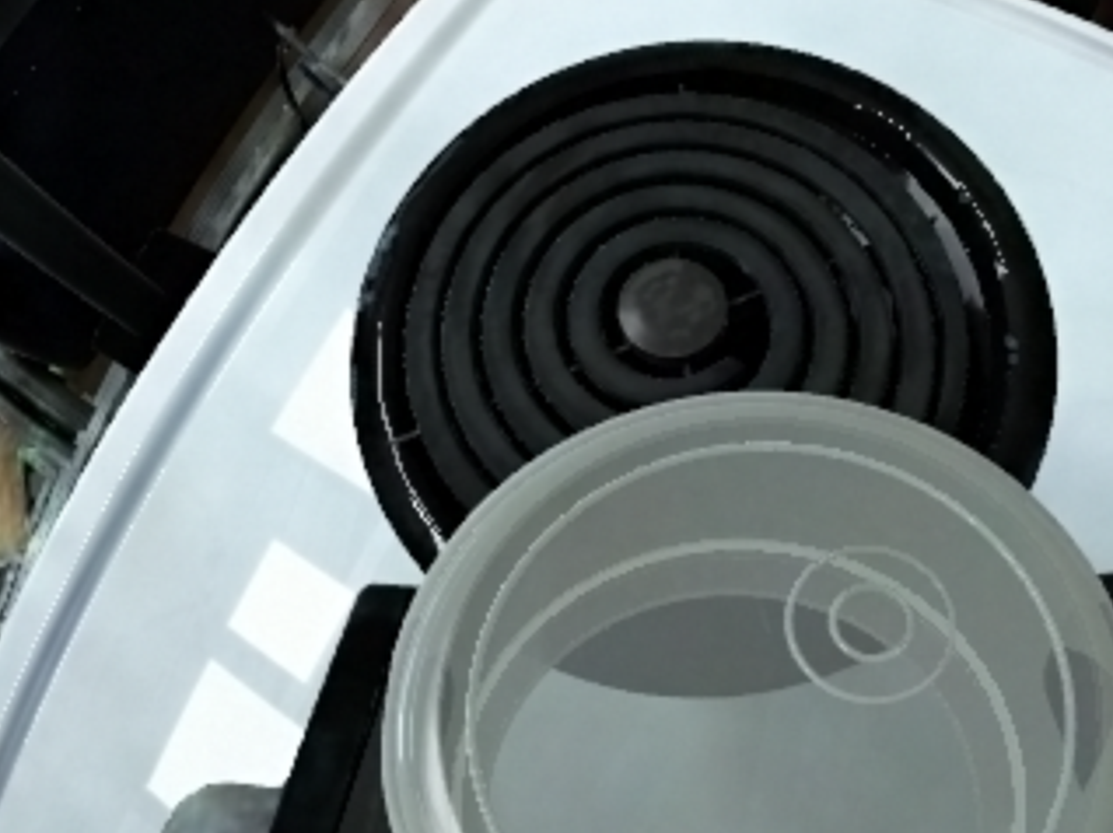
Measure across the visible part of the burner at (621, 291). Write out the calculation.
Actual size ~ 14.4 cm
Endpoints: (406, 326), (940, 240)
Size in pixels = sqrt((940 - 406)**2 + (326 - 240)**2) = 541 px
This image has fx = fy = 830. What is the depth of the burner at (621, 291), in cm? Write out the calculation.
Distance from the camera = focal length * actual size / size in pixels = 830 * 14.4 / 541 = 22.1 cm
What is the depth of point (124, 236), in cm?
39.7
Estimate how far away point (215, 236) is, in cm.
40.4
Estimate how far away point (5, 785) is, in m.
0.161
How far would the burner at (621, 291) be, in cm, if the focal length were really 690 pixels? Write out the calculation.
Distance from the camera = focal length * actual size / size in pixels = 690 * 14.4 / 541 = 18.4 cm
